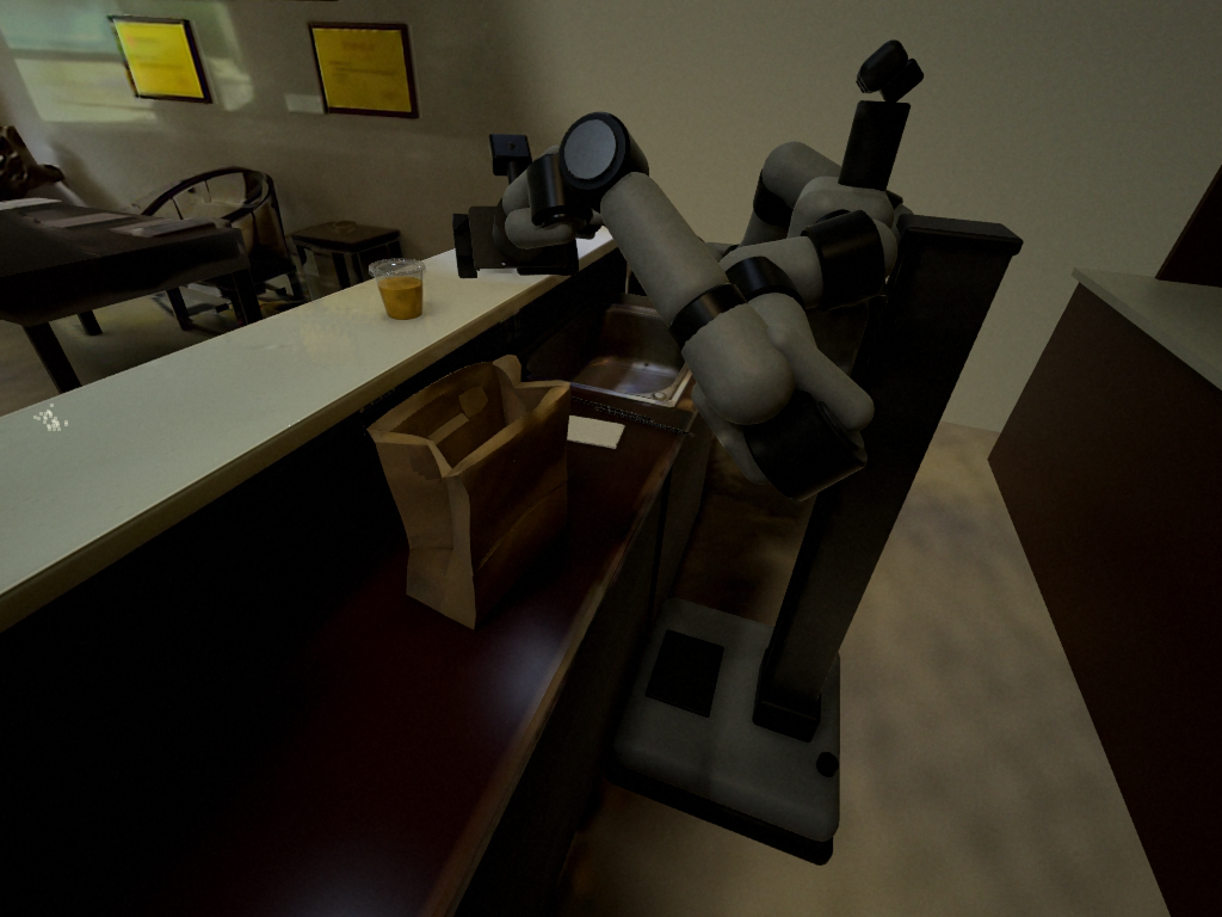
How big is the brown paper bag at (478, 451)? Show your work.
True size ≈ 28.7 cm
Edges: (459, 369), (511, 587)
Apparent size = √((511 - 459)² + (587 - 369)²) = 224 px
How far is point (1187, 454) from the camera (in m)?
1.37
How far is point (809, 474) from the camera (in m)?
0.42
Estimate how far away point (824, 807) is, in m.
1.08
